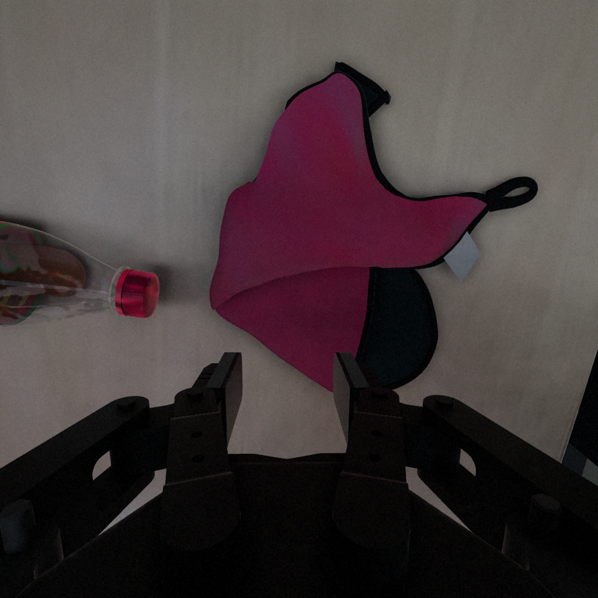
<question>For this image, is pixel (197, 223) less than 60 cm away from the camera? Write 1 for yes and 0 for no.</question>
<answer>1</answer>
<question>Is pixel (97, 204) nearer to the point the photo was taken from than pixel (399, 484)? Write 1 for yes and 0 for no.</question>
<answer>0</answer>
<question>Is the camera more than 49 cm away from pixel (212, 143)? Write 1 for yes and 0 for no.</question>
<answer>0</answer>
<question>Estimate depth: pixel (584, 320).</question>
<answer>~27.5 cm</answer>
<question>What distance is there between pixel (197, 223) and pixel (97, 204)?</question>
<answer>~6.8 cm</answer>
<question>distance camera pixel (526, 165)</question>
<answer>~24.6 cm</answer>
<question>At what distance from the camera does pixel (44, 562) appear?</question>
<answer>~6.6 cm</answer>
